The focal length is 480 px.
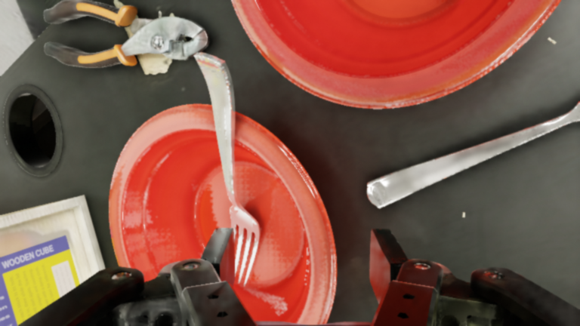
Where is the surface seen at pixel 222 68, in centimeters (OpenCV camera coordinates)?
(-3.3, -4.7, 23.6)

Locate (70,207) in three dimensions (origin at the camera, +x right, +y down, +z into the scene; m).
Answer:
(-0.189, 0.039, 0.413)

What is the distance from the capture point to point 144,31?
0.346 m

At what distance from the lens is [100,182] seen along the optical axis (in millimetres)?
415

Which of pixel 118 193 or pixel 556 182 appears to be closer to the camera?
pixel 556 182

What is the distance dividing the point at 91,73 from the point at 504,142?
31.9cm

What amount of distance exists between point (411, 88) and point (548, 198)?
9.8cm

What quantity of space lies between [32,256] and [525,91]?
1.228ft

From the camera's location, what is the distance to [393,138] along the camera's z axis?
0.283 m

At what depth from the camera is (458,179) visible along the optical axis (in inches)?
10.62

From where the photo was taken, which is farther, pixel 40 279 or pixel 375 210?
pixel 40 279

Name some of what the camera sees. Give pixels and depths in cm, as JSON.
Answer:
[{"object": "silver fork", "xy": [223, 92], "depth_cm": 25.2}, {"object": "pliers", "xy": [160, 32], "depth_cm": 34.1}, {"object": "silver utensil", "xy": [427, 175], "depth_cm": 27.3}]

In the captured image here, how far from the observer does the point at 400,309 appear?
105mm

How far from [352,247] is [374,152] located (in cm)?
6.5

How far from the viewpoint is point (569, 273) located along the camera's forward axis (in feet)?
0.823

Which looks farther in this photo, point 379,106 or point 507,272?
point 379,106

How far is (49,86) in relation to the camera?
425 mm

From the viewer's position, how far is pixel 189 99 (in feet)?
1.153
